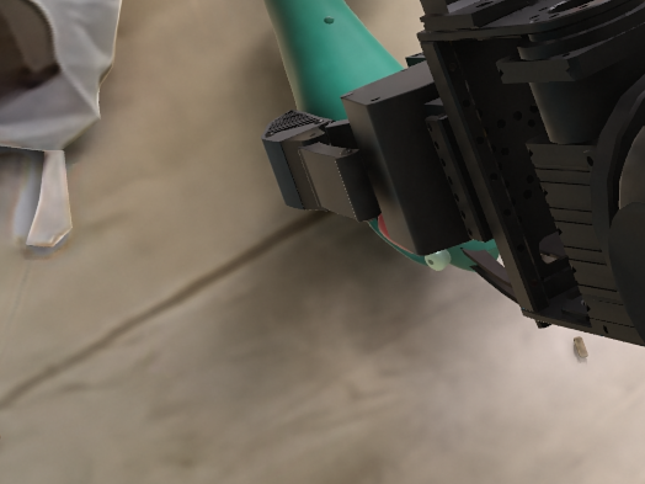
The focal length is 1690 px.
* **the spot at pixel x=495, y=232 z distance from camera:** 52.4 cm
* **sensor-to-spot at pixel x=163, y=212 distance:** 69.5 cm
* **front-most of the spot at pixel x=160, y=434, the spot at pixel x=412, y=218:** the spot at pixel x=412, y=218
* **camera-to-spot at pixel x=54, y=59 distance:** 70.4 cm
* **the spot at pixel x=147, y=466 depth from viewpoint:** 62.6 cm
